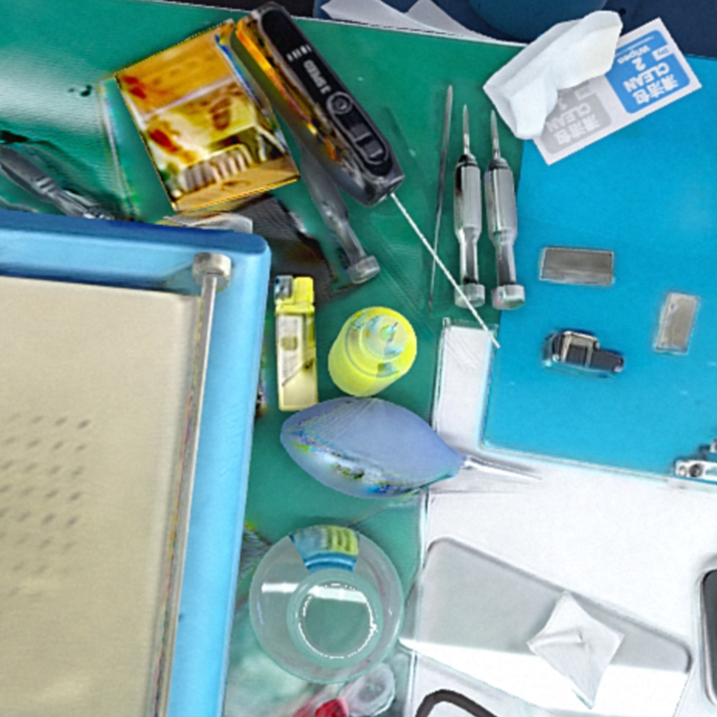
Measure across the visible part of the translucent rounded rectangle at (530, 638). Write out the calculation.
Actual size ≈ 14.3 cm
Edges: (413, 587), (677, 704)
Size in the image = √((677 − 413)² + (704 − 587)²) = 289 px
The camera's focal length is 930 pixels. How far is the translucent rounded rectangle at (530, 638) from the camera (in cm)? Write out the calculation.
Distance = focal length × actual size / size in the image = 930 × 14.3 / 289 = 46.0 cm
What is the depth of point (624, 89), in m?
0.502
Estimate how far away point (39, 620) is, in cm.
37.6
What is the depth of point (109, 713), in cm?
37.0
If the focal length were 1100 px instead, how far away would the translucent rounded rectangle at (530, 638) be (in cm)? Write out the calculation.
Distance = focal length × actual size / size in the image = 1100 × 14.3 / 289 = 54.4 cm
